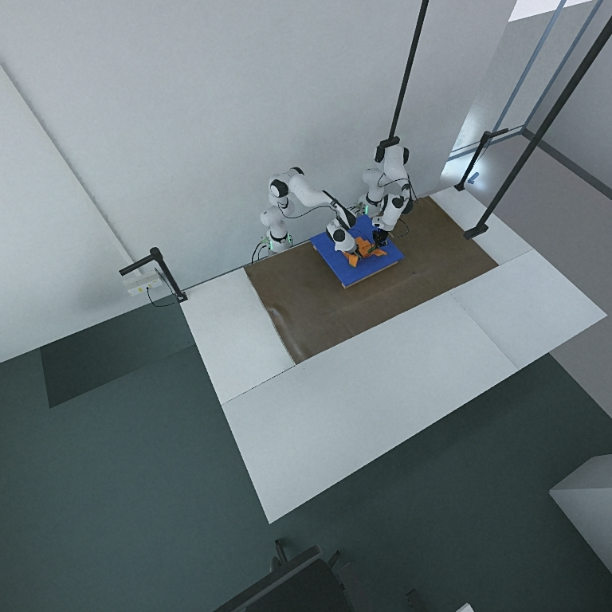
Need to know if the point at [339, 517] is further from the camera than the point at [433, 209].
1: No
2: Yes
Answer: 1
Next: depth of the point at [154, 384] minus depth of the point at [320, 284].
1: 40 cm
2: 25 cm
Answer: 1
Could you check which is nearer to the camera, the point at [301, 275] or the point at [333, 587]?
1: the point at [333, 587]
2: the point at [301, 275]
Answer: 1
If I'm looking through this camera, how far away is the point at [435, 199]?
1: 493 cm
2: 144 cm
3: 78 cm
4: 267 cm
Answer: 4
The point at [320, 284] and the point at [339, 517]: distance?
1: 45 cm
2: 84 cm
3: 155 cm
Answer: 3
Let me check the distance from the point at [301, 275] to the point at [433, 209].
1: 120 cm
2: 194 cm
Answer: 1
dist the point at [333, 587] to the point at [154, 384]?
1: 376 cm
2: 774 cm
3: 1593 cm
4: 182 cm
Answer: 4
